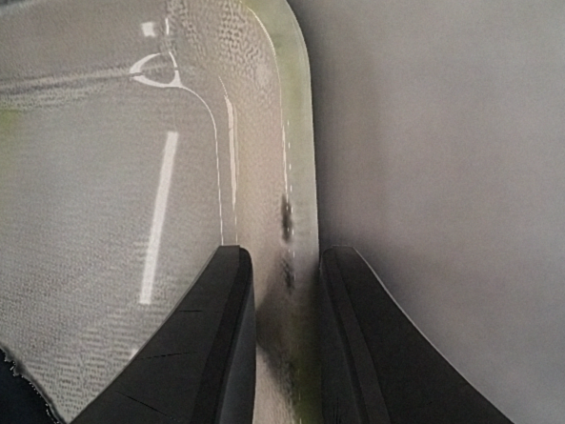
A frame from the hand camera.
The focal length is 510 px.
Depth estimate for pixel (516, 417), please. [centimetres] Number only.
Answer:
8.6
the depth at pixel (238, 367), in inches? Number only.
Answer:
2.4
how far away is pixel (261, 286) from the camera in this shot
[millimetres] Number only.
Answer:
91
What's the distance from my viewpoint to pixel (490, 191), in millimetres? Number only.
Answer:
86
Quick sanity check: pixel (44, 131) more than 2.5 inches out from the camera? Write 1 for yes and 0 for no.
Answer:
1
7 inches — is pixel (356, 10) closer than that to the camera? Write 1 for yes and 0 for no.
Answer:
1
